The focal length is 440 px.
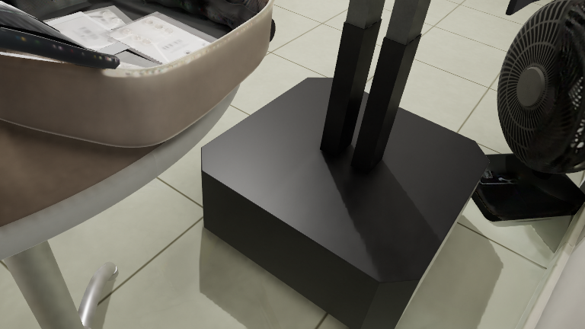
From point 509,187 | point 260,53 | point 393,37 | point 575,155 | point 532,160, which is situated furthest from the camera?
point 509,187

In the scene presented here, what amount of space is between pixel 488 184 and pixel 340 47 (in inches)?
30.19

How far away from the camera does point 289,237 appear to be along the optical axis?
0.973m

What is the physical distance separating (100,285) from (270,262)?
38.3 cm

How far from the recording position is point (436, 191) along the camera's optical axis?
3.541 feet

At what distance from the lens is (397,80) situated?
36.49 inches

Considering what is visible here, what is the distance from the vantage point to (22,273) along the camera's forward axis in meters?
0.613

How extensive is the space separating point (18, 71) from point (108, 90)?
0.056m

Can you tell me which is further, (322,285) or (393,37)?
(322,285)

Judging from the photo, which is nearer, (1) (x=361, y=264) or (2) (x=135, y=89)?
(2) (x=135, y=89)

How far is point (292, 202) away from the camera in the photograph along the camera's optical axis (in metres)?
1.002

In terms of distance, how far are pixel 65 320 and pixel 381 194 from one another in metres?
0.696

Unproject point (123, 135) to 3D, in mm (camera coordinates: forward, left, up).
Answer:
(280, 108, 18)

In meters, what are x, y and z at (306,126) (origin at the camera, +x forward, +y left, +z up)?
(1.221, -0.039, 0.105)

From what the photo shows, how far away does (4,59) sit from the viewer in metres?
0.255

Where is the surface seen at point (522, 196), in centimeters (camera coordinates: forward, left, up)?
(139.0, -72.9, -10.0)

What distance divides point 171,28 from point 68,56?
24.2cm

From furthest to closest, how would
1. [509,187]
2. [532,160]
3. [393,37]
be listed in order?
[509,187], [532,160], [393,37]

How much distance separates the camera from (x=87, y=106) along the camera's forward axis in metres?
0.266

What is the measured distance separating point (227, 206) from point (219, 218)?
0.068m

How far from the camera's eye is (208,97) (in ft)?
1.034

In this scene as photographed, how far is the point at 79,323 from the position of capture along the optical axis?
76.7cm
